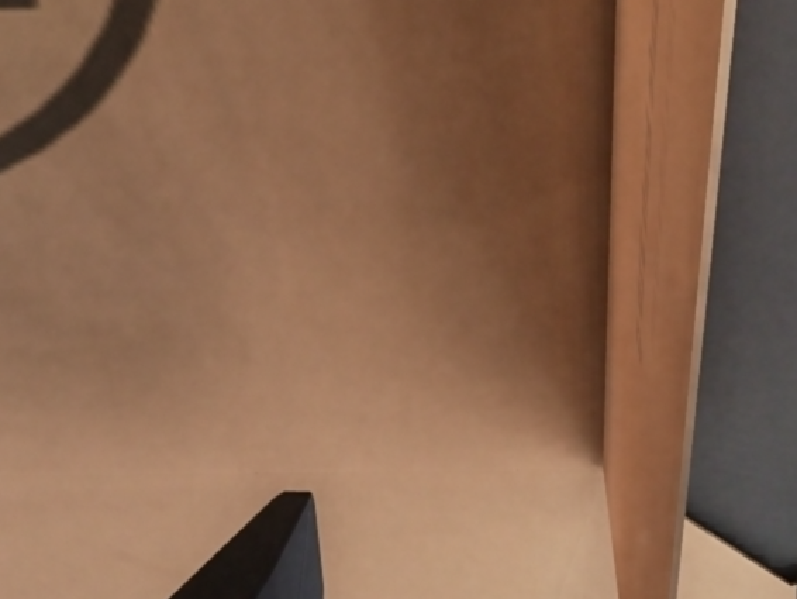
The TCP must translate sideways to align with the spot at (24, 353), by 0.05m to the left.
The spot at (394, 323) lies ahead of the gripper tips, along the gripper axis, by 0.01m.
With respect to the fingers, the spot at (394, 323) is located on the left.
